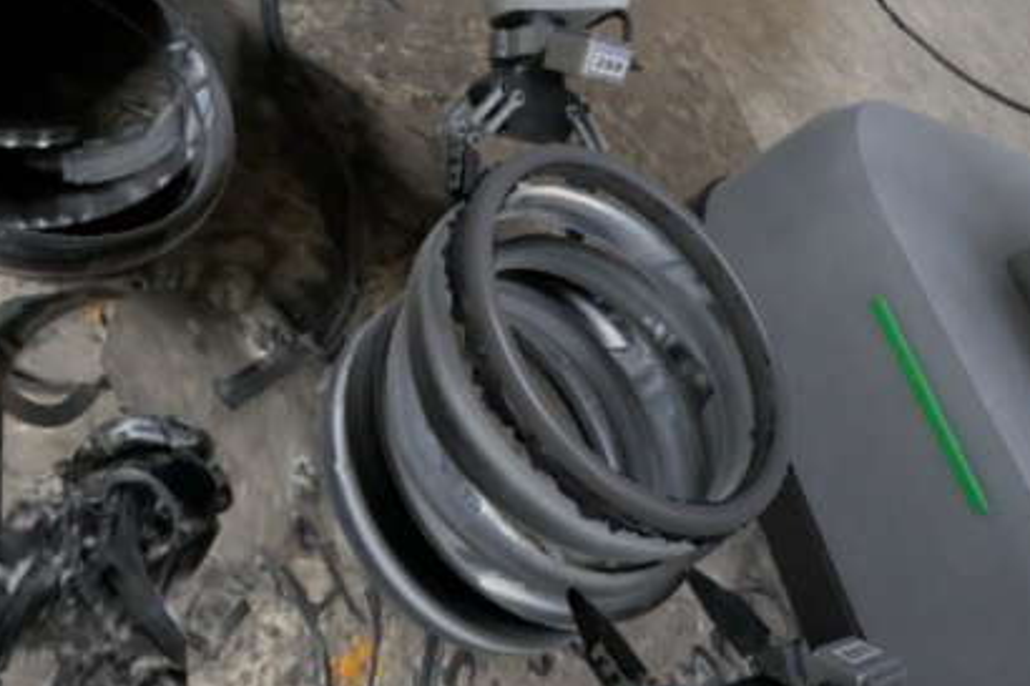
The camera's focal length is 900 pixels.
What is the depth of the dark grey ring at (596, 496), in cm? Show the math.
Actual span ≈ 24.3 cm
Edge pixels: (482, 173), (754, 517)
Span in pixels = √((754 − 482)² + (517 − 173)²) = 439 px
Depth = focal length × actual span ÷ span in pixels = 900 × 24.3 ÷ 439 = 49.8 cm
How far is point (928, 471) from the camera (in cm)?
62.9
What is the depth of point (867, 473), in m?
0.662
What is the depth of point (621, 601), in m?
0.544
